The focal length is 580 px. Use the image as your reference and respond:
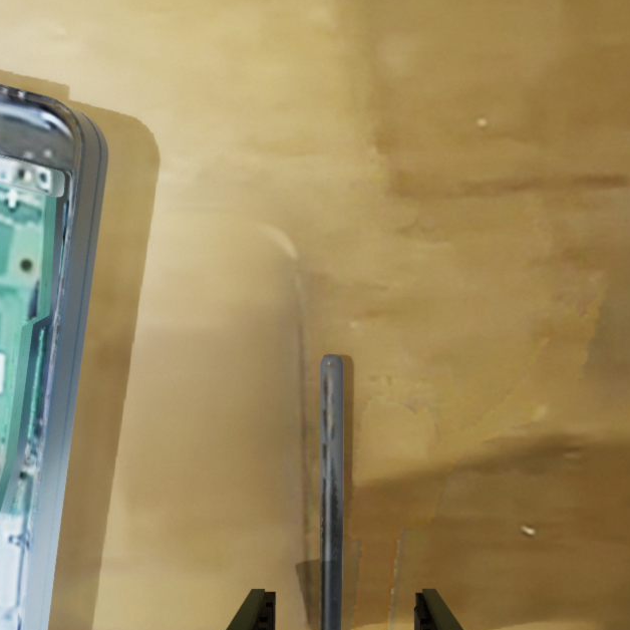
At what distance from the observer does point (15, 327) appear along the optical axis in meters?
0.152

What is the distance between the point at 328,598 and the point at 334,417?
59mm

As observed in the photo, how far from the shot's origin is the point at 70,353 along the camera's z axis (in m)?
0.164

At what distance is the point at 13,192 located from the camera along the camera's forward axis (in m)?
0.147

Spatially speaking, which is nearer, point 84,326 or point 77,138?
point 77,138

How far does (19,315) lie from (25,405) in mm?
27

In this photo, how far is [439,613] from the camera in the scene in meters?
0.146

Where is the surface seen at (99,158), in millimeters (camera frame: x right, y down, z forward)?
(-57, -42, 159)

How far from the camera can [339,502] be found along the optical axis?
174 mm

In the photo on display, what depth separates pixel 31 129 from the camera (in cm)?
15.1

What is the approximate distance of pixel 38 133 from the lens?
0.151m

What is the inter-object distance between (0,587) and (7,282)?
9.0 centimetres

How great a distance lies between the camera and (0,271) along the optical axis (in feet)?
0.492

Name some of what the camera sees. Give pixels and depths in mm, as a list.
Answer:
- long thin dark rod (330, 510): 174 mm

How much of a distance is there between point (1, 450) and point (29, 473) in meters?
0.011

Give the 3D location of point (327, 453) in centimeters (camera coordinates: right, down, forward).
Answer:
(0.4, 4.2, 17.1)
